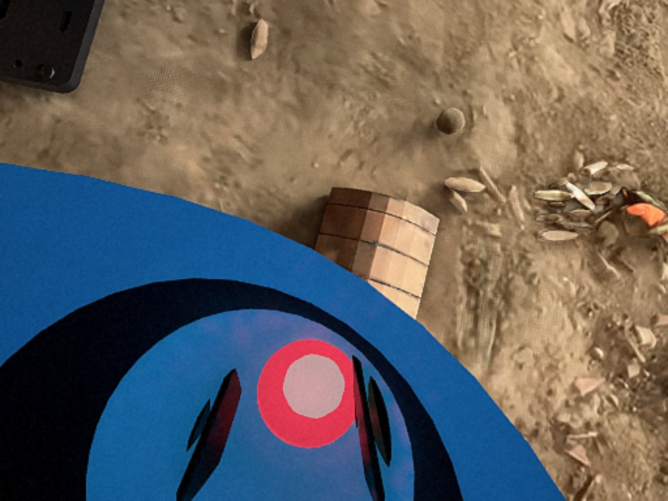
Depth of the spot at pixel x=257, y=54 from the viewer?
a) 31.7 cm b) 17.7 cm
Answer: a)
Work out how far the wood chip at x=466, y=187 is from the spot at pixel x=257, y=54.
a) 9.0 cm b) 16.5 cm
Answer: b)
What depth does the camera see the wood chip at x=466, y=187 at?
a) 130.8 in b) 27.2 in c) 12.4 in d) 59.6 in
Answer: c)
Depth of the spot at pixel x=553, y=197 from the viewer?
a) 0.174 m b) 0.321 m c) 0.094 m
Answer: b)
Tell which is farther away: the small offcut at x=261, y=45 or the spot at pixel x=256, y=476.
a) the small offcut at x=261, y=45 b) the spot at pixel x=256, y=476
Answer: a)
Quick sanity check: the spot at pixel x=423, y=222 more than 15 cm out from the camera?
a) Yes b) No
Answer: a)
